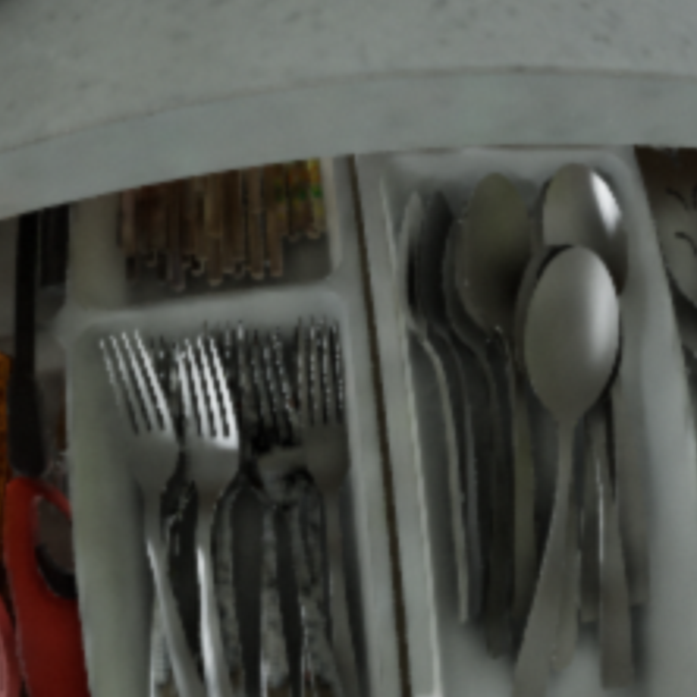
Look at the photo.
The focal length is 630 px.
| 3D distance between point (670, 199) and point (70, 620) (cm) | 31.9 |
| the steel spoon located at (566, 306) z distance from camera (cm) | 24.7 |
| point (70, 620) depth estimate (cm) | 22.7 |
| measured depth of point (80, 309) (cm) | 24.8 |
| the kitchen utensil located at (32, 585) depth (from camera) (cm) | 22.7 |
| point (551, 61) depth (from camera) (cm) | 13.9 |
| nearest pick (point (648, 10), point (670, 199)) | point (648, 10) |
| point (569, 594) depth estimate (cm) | 24.7 |
